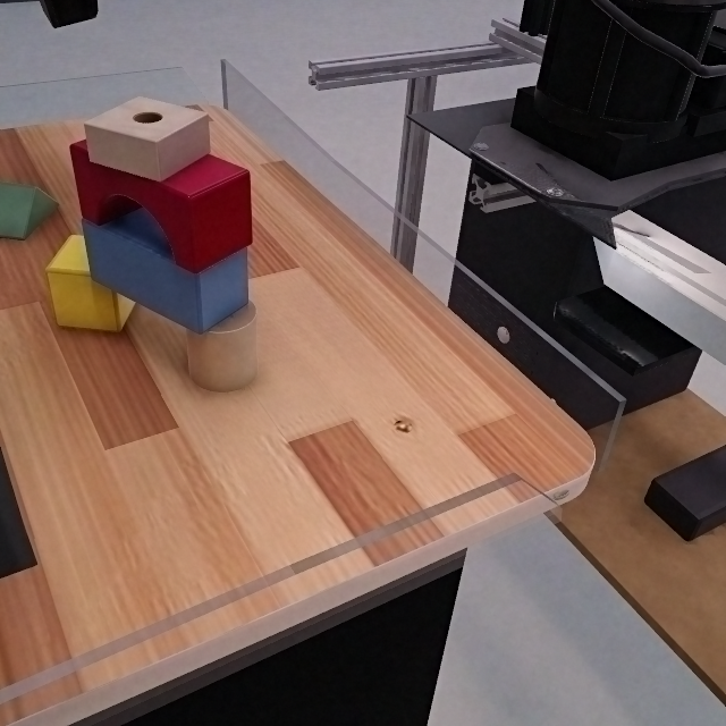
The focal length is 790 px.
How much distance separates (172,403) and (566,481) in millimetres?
151

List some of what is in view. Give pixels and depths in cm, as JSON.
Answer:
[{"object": "natural wood cylinder", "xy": [216, 354], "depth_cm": 29.8}, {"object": "beige block", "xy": [142, 149], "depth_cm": 25.2}, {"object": "red arch block", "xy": [201, 233], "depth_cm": 26.1}]

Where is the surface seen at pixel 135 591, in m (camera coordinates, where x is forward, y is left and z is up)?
(0.237, 0.068, -0.069)

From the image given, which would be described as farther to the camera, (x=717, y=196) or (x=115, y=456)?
(x=717, y=196)

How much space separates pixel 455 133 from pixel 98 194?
273 mm

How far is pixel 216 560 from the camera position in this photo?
0.25 m

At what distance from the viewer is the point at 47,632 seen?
8.83 inches

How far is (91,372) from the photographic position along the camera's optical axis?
0.32m

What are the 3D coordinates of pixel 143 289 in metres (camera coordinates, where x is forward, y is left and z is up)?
(0.295, 0.082, 0.027)

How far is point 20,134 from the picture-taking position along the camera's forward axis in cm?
48.7

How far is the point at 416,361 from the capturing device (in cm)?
33.5

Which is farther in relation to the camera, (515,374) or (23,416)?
(515,374)

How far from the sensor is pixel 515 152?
0.47 meters

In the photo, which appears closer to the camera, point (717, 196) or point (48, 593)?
point (48, 593)

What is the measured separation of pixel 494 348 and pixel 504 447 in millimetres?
62

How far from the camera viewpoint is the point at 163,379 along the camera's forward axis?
31.4 cm

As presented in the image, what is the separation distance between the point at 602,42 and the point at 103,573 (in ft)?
1.17

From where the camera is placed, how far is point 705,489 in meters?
0.75
